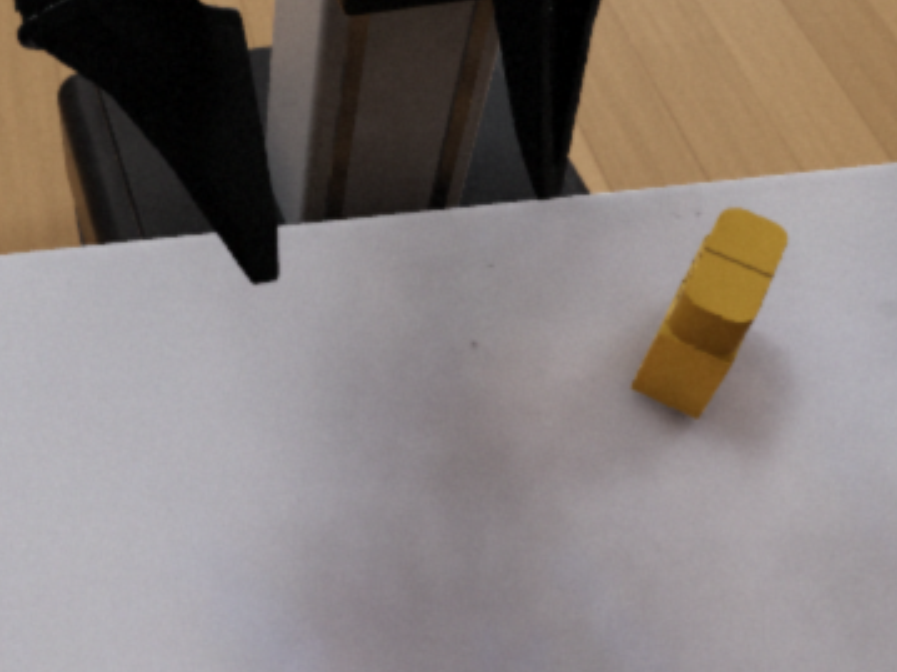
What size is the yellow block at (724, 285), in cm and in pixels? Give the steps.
Physical span ≈ 8.3 cm
Endpoints: (665, 404), (760, 215)
Span in pixels = √((760 - 665)² + (404 - 215)²) = 212 px
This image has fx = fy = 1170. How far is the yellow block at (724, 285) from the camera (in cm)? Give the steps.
Depth = focal length × physical span / span in pixels = 1170 × 8.3 / 212 = 45.8 cm
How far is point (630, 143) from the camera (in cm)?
168.4
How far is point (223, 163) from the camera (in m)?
0.29
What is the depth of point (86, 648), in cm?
40.2
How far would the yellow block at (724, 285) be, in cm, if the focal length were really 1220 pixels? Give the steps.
Depth = focal length × physical span / span in pixels = 1220 × 8.3 / 212 = 47.8 cm
